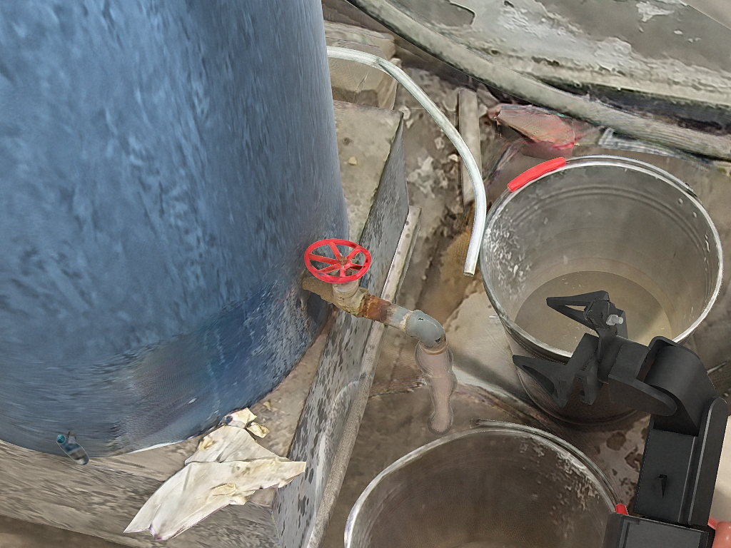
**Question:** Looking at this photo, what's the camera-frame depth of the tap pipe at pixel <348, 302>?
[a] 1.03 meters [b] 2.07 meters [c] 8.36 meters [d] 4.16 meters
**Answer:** [b]

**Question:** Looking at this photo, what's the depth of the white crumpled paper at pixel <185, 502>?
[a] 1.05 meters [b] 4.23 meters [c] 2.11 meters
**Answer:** [c]

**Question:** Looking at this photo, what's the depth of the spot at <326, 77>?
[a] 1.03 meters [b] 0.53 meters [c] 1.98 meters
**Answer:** [c]

